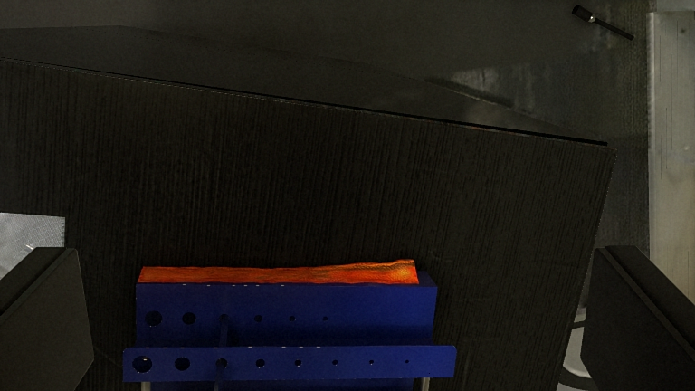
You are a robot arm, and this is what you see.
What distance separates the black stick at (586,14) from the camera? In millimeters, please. Roughly 1389 mm.
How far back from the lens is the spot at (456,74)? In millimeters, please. Somewhere near 1403 mm.
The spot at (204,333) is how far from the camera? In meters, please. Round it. Around 0.41 m.
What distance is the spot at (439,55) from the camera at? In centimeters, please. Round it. About 139 cm.
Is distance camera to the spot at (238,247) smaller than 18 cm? Nope.
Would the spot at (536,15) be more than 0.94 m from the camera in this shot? Yep.
